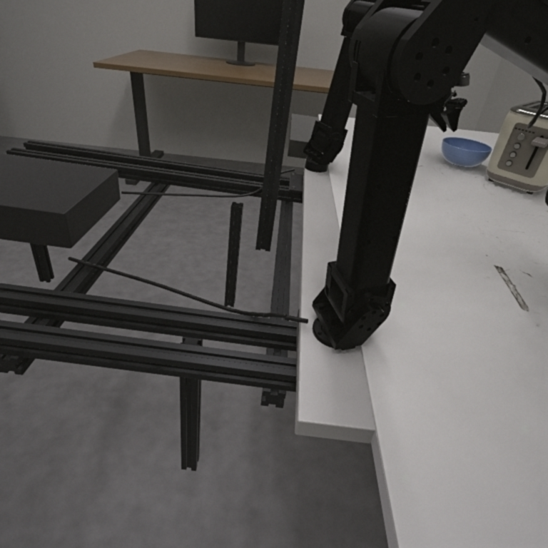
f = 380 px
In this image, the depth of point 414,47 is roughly twenty-seven centimetres.
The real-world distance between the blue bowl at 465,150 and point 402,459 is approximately ninety-four centimetres.
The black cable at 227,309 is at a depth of fifty-eight centimetres.
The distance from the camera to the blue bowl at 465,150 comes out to one hundred four centimetres.
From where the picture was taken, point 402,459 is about thirty-six centimetres away.
